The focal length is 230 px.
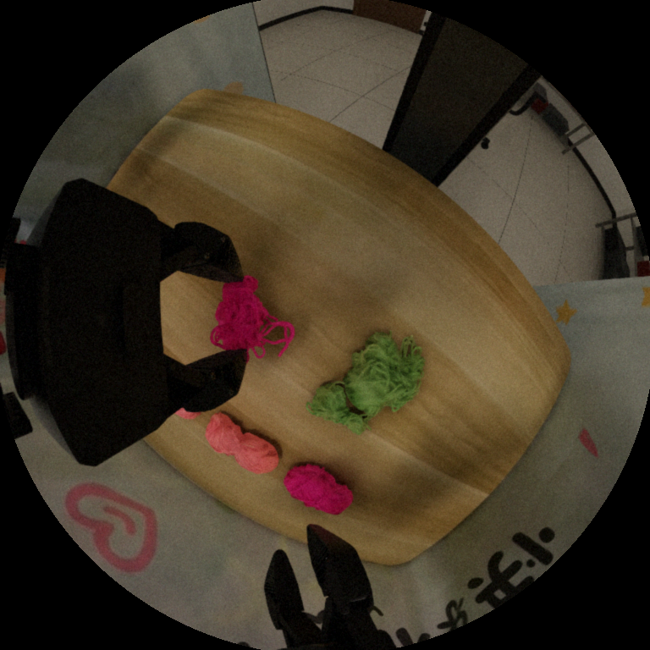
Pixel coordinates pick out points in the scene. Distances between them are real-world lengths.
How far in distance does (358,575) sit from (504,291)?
0.376 metres

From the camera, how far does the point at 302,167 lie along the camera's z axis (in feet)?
0.834

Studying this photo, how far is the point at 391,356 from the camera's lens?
0.758ft

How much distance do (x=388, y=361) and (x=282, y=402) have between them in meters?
0.138

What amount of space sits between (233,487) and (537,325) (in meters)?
0.561

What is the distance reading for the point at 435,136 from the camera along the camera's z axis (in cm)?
25.8

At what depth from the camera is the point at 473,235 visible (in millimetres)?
259

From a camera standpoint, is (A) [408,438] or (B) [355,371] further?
(A) [408,438]

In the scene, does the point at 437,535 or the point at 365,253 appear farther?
the point at 437,535

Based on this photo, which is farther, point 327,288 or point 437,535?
point 437,535

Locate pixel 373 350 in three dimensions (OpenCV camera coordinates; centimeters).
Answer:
(5.1, 2.7, 23.3)

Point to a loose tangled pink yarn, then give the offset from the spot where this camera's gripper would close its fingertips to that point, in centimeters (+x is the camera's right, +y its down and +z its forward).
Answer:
(231,327), offset (-0.5, 1.1, -1.6)

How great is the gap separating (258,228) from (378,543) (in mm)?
568

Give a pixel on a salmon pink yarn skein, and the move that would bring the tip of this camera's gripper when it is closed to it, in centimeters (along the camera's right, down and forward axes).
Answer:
[252,458], offset (-1.3, 16.8, 3.5)

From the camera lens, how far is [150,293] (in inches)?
2.47

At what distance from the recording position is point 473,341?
0.870 feet

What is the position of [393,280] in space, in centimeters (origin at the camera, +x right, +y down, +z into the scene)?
(8.3, -5.3, 26.2)

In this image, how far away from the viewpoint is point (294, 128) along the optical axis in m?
0.250

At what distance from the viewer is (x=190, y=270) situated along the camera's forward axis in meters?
0.128
